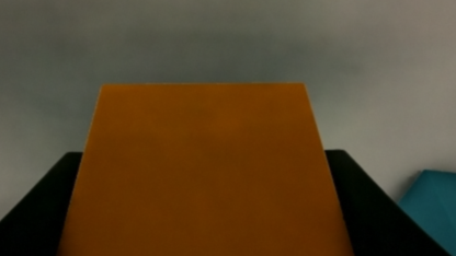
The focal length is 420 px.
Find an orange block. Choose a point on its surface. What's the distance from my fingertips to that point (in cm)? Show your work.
Where the fingertips would meet: at (204, 193), depth ≈ 8.5 cm
Orange block: at (157, 239), depth ≈ 5.8 cm
Forward = object depth − fingertip depth = 5.8 − 8.5 = -2.7 cm
Right of the fingertips ≈ -0.6 cm
Down from the fingertips ≈ 0.2 cm
Distance = √(forward² + right² + down²) = √((-2.7)² + (-0.6)² + 0.2²) = 2.8 cm
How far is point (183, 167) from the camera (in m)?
0.07
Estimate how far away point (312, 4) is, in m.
0.12
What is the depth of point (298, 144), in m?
0.07
